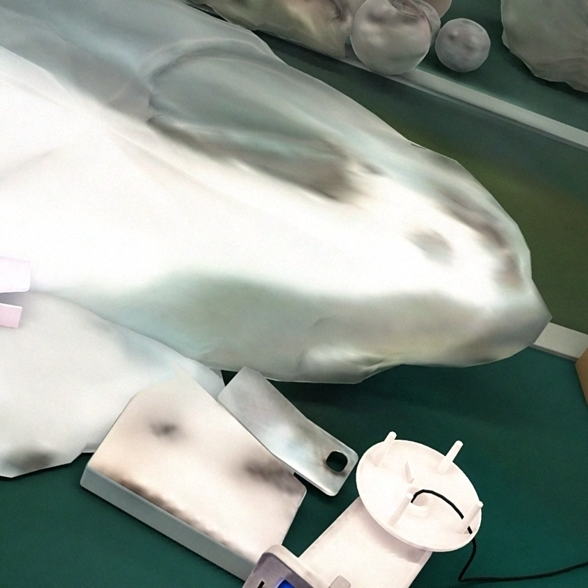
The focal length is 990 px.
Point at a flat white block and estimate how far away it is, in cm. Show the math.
Location: (187, 488)
Edge pixels: (118, 417), (288, 530)
Size in pixels = sqrt((288 - 118)**2 + (530 - 417)**2) = 204 px
True size ~ 13.0 cm
Depth = focal length * true size / size in pixels = 990 * 13.0 / 204 = 63.1 cm
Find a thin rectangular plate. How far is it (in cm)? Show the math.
Location: (308, 451)
Edge pixels: (228, 383), (345, 480)
Size in pixels = sqrt((345 - 228)**2 + (480 - 383)**2) = 152 px
True size ~ 10.5 cm
Depth = focal length * true size / size in pixels = 990 * 10.5 / 152 = 68.4 cm
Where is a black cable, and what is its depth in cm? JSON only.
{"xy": [464, 568], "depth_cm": 64.3}
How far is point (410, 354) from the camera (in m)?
0.736
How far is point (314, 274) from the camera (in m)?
0.705
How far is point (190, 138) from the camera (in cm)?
71.3
